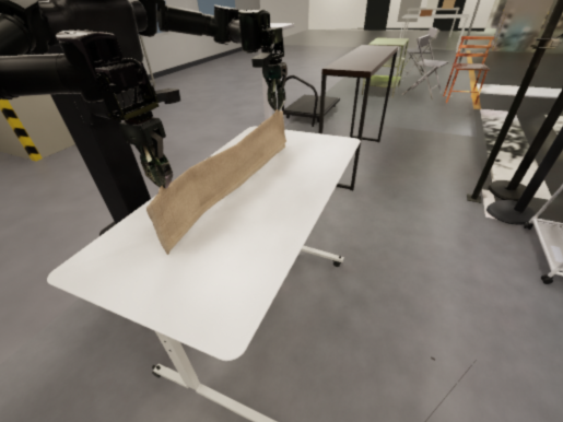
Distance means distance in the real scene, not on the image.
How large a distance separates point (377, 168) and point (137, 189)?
2.151m

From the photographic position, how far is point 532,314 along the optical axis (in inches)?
59.13

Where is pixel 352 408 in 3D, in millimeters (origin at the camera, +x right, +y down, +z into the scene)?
(296, 825, 1165)

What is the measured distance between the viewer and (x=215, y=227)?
3.010 feet

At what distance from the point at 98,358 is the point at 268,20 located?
165.7cm

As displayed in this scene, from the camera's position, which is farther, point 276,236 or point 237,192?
point 237,192

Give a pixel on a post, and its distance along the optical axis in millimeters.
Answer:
(513, 213), 2142 millimeters

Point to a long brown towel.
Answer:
[174, 212]

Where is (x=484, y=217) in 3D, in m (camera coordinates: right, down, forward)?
(1.514, 0.052, 2.180)

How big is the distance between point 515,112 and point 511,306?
1267mm

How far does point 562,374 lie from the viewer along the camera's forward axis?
125.2cm

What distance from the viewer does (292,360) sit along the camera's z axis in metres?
1.338

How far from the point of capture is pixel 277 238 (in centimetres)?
86.3

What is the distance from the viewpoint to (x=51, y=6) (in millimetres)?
875

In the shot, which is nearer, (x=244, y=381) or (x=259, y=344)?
(x=244, y=381)

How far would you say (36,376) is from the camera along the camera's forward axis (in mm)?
1309

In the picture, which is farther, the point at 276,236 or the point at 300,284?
the point at 300,284

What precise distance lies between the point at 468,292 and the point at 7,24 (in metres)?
2.157

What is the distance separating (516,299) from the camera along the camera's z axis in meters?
1.582

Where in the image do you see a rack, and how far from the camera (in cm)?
(558, 250), 175.8 cm
